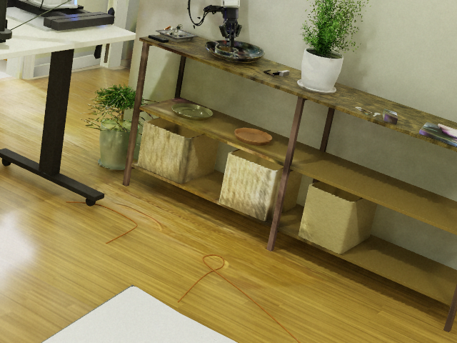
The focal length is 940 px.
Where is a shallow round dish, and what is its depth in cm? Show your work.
Location: (194, 109)
Edge pixels: (171, 108), (212, 115)
Size in pixels = √((212 − 171)² + (115 − 108)²) = 42 px
Physical size ≈ 20.3 cm
Depth = focal length × physical size / size in pixels = 940 × 20.3 / 42 = 454.3 cm
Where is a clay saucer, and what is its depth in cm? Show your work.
Location: (250, 133)
Edge pixels: (234, 133), (272, 139)
Size in pixels = √((272 − 234)² + (139 − 133)²) = 38 px
Physical size ≈ 17.7 cm
Depth = focal length × physical size / size in pixels = 940 × 17.7 / 38 = 437.8 cm
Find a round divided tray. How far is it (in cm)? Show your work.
Location: (248, 53)
Edge pixels: (205, 47), (263, 55)
Size in pixels = √((263 − 205)² + (55 − 47)²) = 59 px
Physical size ≈ 26.8 cm
Depth = focal length × physical size / size in pixels = 940 × 26.8 / 59 = 427.0 cm
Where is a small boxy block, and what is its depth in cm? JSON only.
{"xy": [391, 114], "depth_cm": 385.5}
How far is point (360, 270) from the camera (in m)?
4.276
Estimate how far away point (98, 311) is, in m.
3.526
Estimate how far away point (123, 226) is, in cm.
427.0
